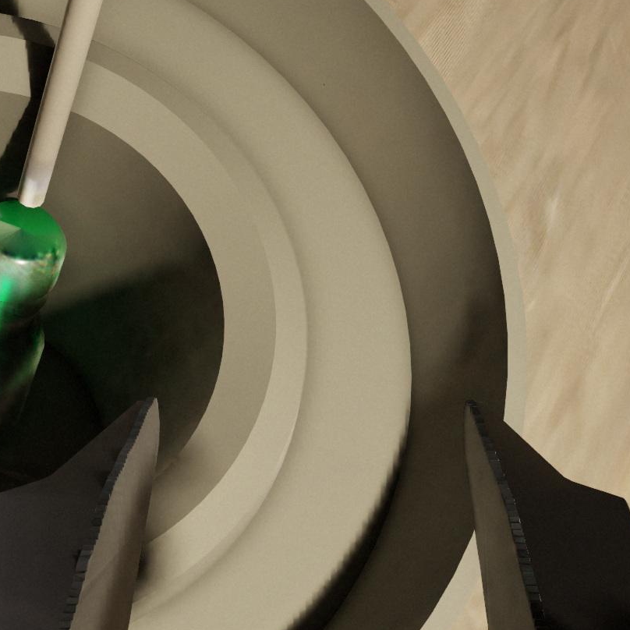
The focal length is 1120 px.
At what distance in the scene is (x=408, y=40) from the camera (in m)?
0.242

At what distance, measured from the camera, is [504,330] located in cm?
22.5

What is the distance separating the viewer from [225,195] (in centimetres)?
23.4

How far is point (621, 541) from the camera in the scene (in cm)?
11.1

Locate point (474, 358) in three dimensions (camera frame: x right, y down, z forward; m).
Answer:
(0.033, 0.009, 0.233)

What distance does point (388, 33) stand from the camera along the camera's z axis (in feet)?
0.793

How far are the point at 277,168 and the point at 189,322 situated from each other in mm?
40

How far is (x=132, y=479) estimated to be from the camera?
13.3cm

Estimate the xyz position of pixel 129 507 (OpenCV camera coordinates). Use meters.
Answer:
(-0.022, 0.022, 0.130)

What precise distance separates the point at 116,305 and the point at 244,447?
0.089 meters

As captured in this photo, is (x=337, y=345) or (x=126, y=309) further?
(x=126, y=309)

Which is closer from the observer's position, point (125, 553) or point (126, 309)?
point (125, 553)

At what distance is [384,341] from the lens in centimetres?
24.8

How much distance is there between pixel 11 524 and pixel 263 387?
108 mm

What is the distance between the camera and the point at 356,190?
26.0cm

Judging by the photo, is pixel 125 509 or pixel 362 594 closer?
pixel 125 509

